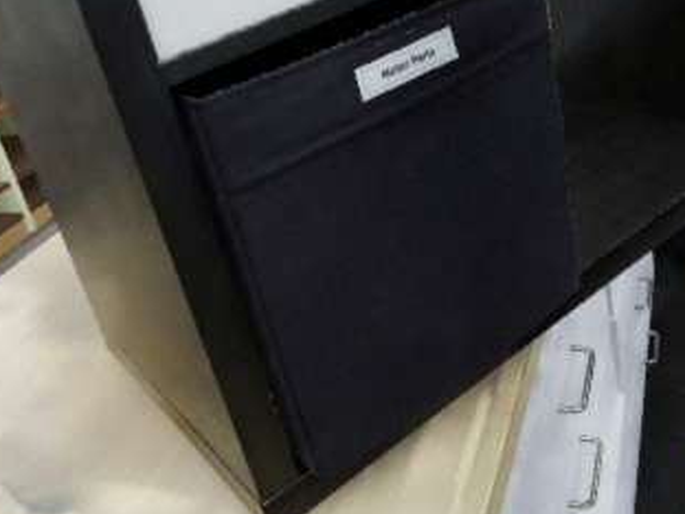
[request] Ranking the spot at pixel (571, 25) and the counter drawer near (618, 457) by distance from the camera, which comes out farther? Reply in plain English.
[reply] Of the spot at pixel (571, 25) and the counter drawer near (618, 457), the camera is farther from the counter drawer near (618, 457).
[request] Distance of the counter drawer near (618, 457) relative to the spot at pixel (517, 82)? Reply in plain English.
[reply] Taking depth into account, the spot at pixel (517, 82) and the counter drawer near (618, 457) are 81.9 centimetres apart.
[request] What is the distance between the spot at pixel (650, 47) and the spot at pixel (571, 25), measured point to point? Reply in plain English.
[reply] A string stretched from the spot at pixel (650, 47) to the spot at pixel (571, 25) would measure 11.9 centimetres.
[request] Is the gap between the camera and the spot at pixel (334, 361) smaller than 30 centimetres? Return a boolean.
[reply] False
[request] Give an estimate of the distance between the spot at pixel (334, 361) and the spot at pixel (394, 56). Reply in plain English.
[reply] Measured in 3D, the distance from the spot at pixel (334, 361) to the spot at pixel (394, 56) is 23.4 centimetres.
